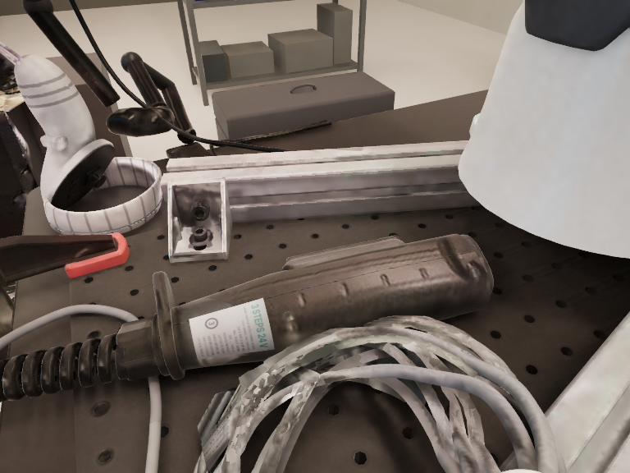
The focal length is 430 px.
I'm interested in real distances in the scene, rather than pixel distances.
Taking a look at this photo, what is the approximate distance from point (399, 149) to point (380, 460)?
8.81 inches

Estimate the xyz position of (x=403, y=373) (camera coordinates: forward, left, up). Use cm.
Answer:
(16.8, -3.4, -5.3)

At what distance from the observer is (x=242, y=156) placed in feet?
1.091

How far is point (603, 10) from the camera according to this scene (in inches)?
6.67

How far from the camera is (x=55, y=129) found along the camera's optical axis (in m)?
0.325

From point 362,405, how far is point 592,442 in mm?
94

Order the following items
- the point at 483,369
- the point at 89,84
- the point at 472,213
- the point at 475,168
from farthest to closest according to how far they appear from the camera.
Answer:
the point at 89,84
the point at 472,213
the point at 475,168
the point at 483,369

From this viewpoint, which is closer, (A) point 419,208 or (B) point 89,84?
(A) point 419,208

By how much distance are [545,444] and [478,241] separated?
0.201m

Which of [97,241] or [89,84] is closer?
[97,241]

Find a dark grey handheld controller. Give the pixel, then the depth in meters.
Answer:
(381, 302), 0.221 meters

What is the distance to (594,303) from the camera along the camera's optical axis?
0.258 m

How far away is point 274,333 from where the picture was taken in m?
0.211

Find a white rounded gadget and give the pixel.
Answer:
(63,182)

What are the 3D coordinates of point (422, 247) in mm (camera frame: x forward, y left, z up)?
(244, -61, -6)

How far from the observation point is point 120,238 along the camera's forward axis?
30.3 centimetres

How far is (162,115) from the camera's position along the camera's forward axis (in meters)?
0.404

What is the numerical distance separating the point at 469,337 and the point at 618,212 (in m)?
0.090

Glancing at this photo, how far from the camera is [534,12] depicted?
197mm
